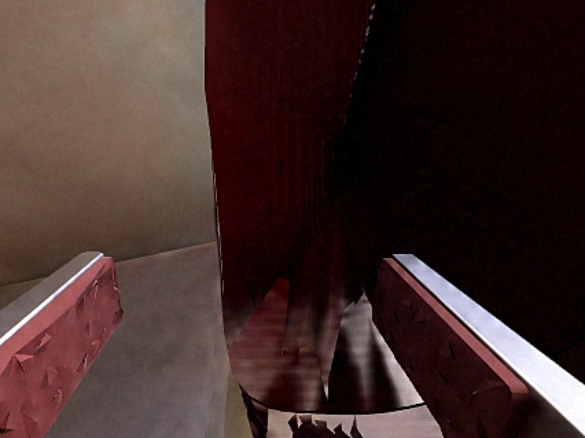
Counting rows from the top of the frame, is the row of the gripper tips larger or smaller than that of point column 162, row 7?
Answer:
larger
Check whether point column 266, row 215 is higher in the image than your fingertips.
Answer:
yes
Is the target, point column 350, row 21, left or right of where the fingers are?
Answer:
right
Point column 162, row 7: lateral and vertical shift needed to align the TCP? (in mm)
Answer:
left: 74 millimetres and up: 127 millimetres
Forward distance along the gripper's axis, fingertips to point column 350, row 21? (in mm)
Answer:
around 34 millimetres
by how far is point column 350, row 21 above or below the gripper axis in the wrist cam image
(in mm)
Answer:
up: 62 millimetres
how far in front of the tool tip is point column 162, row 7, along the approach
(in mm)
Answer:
around 259 millimetres
